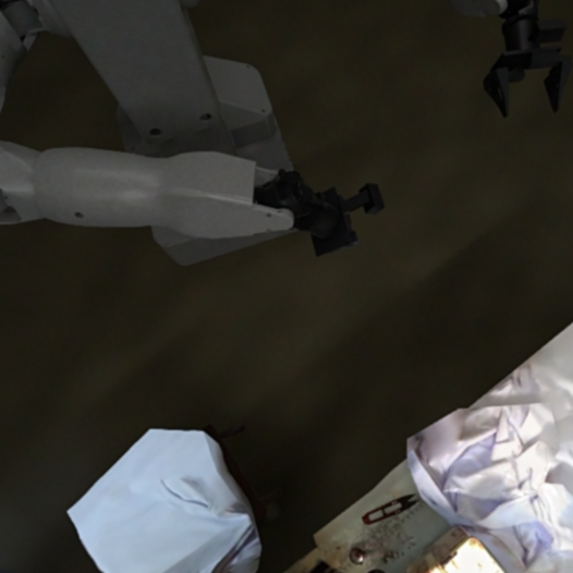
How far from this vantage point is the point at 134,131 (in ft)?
4.893

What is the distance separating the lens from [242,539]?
94.3cm

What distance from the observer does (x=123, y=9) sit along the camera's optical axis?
0.789m

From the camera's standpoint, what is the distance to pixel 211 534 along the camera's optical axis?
37.27 inches

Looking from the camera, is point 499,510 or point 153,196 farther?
point 499,510

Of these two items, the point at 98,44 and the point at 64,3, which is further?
the point at 98,44

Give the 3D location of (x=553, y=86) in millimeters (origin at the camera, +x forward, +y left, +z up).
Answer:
(791, -487, 364)

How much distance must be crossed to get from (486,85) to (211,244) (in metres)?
1.023

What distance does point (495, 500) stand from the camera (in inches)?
29.17

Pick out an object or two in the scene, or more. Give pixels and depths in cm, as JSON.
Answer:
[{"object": "white fabric", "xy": [529, 538], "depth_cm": 72.8}]

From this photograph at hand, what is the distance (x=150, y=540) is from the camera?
95.6 cm

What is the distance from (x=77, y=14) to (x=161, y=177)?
14.62 inches

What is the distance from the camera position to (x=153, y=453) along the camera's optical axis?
39.18 inches

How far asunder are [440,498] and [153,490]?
1.881ft

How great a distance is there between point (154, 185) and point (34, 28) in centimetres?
49.1

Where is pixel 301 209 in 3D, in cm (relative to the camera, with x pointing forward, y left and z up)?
(64.5, -2.3, 10.7)

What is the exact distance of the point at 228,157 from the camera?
659mm

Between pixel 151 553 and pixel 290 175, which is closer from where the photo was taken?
pixel 290 175
